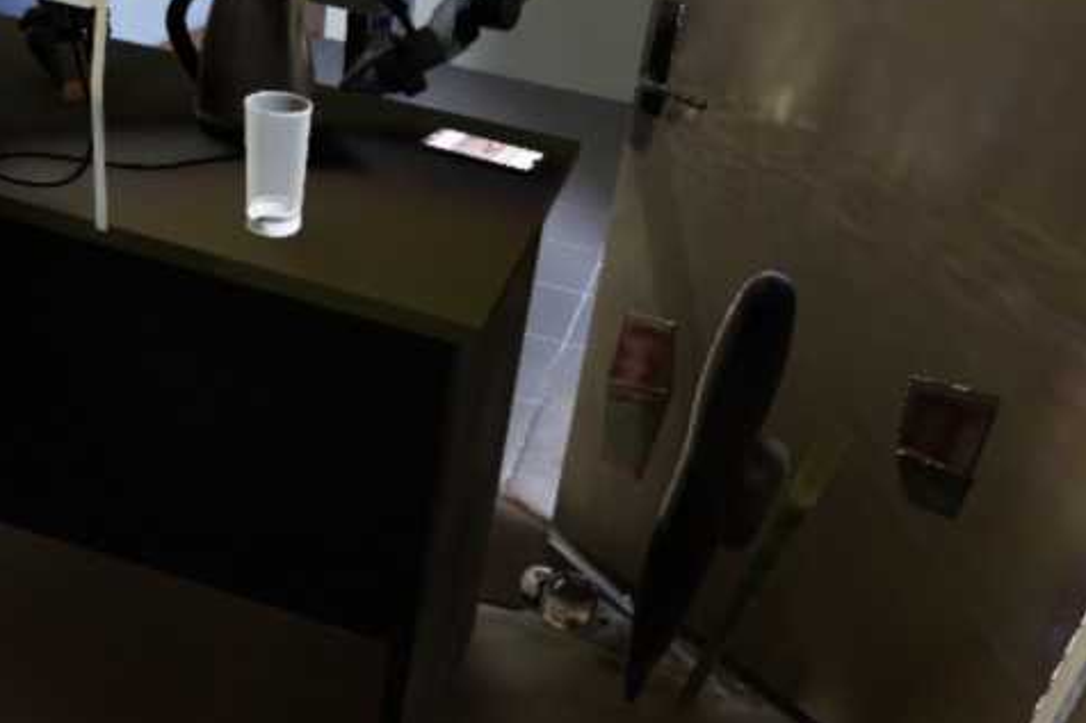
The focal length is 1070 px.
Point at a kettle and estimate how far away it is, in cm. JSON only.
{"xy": [263, 1], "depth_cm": 127.7}
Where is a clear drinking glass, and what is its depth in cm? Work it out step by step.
Pixel: (274, 160)
Opposite edges: (278, 94), (278, 236)
Span in pixels = 236 - 94 = 142 px
Real span ≈ 15.0 cm
Distance = focal length × real span / span in pixels = 1070 × 15.0 / 142 = 113.0 cm
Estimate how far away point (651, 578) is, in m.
1.38
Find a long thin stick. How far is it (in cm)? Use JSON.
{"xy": [792, 518], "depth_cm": 111.2}
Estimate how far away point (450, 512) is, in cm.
134.9
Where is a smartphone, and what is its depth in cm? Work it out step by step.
Pixel: (468, 151)
Opposite edges: (424, 137), (540, 166)
Span in pixels = √((540 - 424)² + (166 - 137)²) = 120 px
Real span ≈ 16.4 cm
Distance = focal length × real span / span in pixels = 1070 × 16.4 / 120 = 146.2 cm
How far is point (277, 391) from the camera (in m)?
1.20
